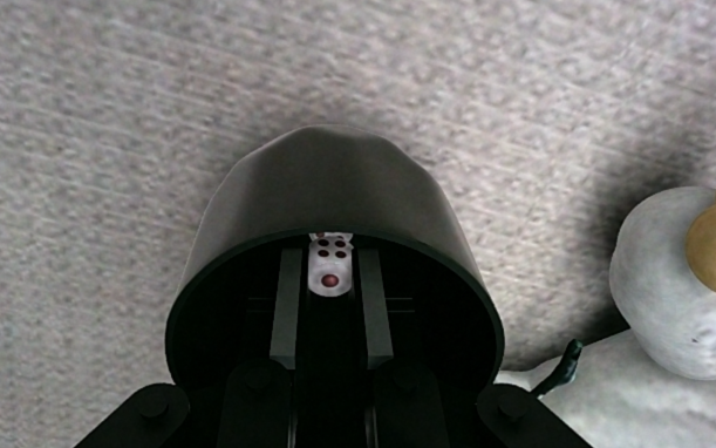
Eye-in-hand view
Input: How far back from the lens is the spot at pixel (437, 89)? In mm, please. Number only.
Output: 165
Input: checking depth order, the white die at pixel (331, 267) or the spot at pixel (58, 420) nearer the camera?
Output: white die at pixel (331, 267)
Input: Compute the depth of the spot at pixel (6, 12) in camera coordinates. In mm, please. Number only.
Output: 145
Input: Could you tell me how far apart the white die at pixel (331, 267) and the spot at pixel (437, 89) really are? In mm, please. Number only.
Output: 63
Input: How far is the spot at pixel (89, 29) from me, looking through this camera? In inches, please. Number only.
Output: 5.9
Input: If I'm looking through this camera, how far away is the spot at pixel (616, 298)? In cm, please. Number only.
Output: 18.3
